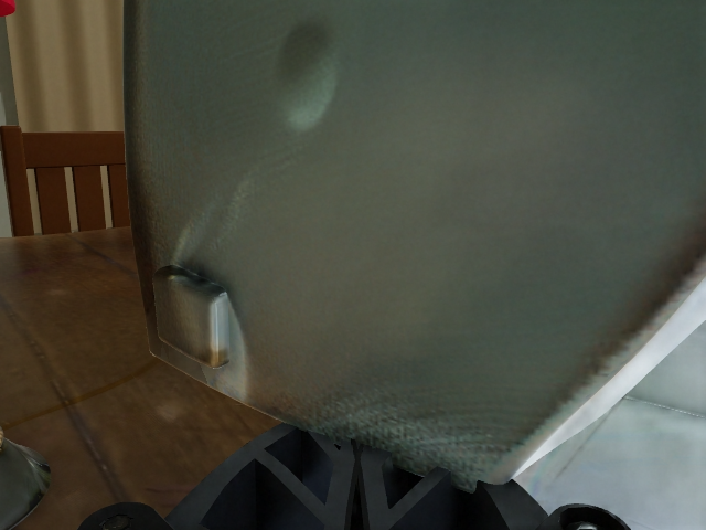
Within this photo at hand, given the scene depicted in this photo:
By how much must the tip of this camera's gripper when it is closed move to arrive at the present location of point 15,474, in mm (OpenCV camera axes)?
(-233, 115, 295)

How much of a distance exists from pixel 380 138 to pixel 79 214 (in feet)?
4.97

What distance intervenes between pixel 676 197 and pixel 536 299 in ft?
0.06

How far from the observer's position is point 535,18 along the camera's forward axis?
0.06 m

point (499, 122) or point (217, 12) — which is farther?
point (217, 12)

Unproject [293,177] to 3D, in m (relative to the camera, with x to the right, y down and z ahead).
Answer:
(-0.008, -0.012, 0.084)

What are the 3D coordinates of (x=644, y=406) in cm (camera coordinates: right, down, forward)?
(12.6, 6.1, 25.9)

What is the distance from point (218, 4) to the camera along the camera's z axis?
88 mm

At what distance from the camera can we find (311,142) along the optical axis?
3.22 inches

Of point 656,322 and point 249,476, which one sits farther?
point 249,476

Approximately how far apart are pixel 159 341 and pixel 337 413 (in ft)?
0.15

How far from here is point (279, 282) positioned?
9.0 cm

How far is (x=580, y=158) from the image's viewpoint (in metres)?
0.06

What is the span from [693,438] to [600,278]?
0.21 metres

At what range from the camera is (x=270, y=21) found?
0.08m

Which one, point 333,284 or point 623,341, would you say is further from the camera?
point 333,284

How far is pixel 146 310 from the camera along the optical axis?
0.392 feet

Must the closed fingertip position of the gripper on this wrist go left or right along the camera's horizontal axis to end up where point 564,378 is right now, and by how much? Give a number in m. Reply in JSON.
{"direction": "right", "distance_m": 0.023}

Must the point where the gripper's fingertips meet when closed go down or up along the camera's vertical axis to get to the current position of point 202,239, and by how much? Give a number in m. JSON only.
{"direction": "up", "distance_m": 0.034}

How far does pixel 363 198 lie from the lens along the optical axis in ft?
0.26

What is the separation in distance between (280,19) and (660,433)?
0.748 ft

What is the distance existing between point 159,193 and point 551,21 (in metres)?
0.07

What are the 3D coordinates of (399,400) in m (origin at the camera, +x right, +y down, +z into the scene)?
(0.006, 0.018, 0.081)

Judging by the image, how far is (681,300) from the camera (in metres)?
0.06

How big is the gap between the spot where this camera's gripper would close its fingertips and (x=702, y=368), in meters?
0.19
